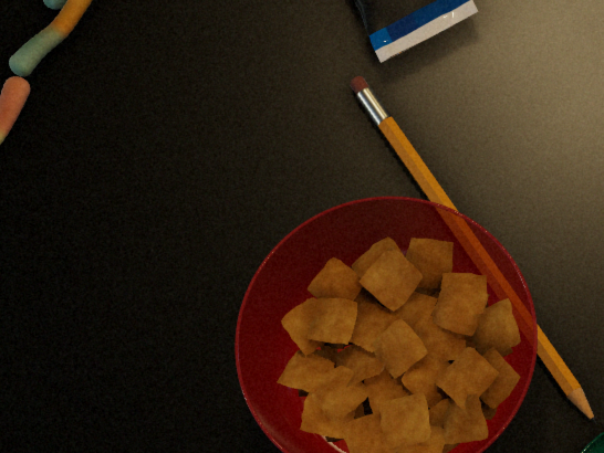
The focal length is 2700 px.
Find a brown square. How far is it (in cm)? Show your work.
Pixel: (408, 345)
Edge pixels: (383, 331), (412, 364)
Size in the image = √((412 - 383)² + (364 - 331)²) = 44 px
True size ≈ 1.8 cm
Distance from the camera = focal length · true size / size in the image = 2700 · 1.8 / 44 = 110.5 cm
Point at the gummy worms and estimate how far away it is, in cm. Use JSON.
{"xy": [0, 126], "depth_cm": 116.9}
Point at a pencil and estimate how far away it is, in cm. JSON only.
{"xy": [361, 86], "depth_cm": 114.9}
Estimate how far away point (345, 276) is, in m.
1.108
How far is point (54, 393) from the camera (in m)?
1.138
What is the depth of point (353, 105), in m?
1.155
